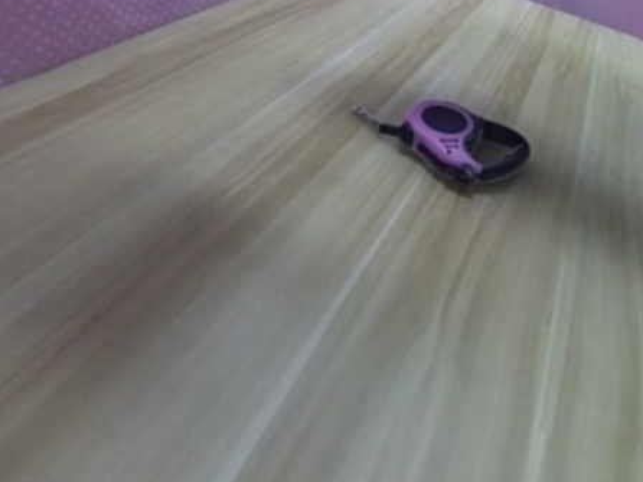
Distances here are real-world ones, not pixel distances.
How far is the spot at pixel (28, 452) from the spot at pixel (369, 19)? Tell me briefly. Roughly 564mm in a straight line.
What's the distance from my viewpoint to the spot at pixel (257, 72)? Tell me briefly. Approximately 511mm.
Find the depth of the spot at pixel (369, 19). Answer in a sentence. The depth is 623mm.
